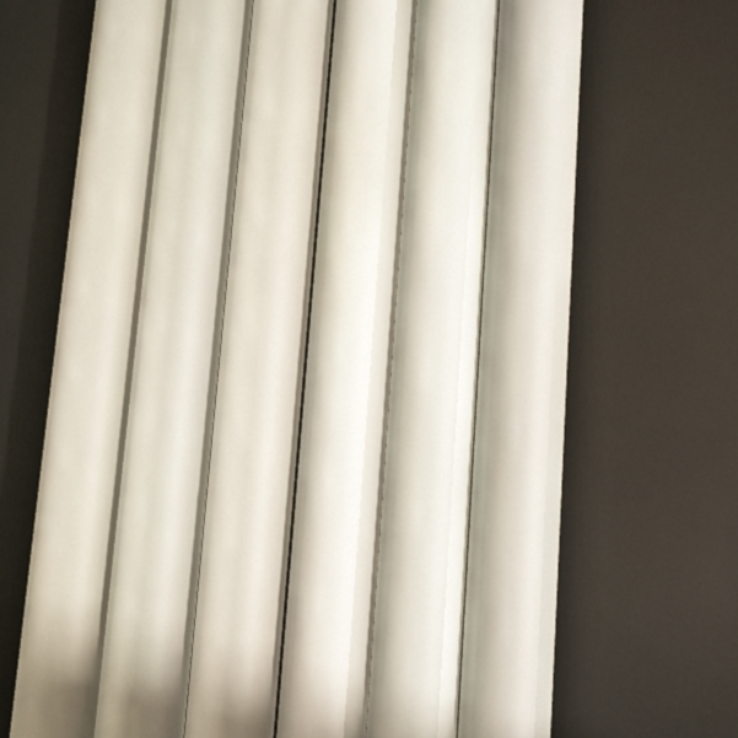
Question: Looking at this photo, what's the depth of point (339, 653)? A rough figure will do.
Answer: roughly 0.09 m

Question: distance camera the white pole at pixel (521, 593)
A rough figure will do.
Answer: roughly 0.09 m

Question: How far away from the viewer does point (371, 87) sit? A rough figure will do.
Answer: roughly 0.10 m

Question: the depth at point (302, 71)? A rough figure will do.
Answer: roughly 0.10 m

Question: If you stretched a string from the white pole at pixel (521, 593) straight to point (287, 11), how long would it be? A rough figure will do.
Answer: roughly 0.07 m

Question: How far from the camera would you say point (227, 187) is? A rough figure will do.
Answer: roughly 0.10 m

